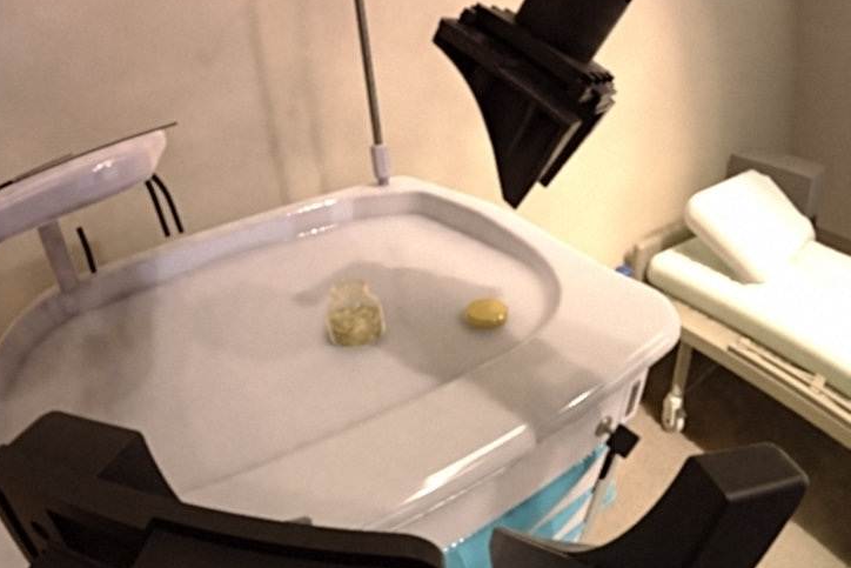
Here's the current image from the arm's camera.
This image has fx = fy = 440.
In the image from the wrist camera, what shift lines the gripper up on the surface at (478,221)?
Lining up the fingers on the surface at (478,221) means moving them 0.080 meters right and 0.049 meters up.

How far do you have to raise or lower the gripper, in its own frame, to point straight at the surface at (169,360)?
The TCP, moving up or down in gripper coordinates to center on the surface at (169,360), needs to go 0.048 meters down.

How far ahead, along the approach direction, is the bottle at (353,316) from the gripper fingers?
The forward distance from the fingertips along the approach axis to the bottle at (353,316) is 0.210 meters.

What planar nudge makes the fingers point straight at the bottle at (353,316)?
The alignment correction needed for the bottle at (353,316) in the tool frame is 0.045 meters left and 0.003 meters up.

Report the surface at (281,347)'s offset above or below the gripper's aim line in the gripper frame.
The TCP, moving up or down in the gripper frame to center on the surface at (281,347), needs to go 0.033 meters down.

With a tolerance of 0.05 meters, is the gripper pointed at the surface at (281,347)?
no

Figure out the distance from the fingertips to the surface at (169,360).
Right now, the surface at (169,360) is 0.314 meters from the gripper tips.

